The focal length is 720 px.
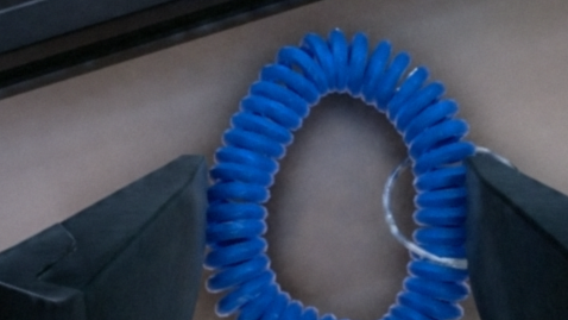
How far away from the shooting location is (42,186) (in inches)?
5.17

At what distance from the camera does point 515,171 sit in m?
0.10

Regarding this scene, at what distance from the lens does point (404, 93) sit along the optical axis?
11.6 centimetres

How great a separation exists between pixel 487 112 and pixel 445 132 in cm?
2.2

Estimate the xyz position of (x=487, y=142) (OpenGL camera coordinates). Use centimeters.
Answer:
(3.7, 0.3, -12.9)

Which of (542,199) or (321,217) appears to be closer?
(542,199)

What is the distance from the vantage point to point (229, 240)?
0.12m

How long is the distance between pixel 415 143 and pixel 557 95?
0.112 feet

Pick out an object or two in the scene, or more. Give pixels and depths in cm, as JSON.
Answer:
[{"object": "blue ring", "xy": [439, 259], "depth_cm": 11.0}]

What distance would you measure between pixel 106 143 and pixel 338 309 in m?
0.05

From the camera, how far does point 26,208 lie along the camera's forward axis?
0.13 meters

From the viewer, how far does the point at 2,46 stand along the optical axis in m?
0.12

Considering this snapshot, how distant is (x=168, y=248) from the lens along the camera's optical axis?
9.2cm

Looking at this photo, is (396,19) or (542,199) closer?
(542,199)

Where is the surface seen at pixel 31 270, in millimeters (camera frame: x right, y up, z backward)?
(-24, -11, -71)

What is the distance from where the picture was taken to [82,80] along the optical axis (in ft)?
0.44

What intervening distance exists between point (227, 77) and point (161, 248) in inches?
2.02
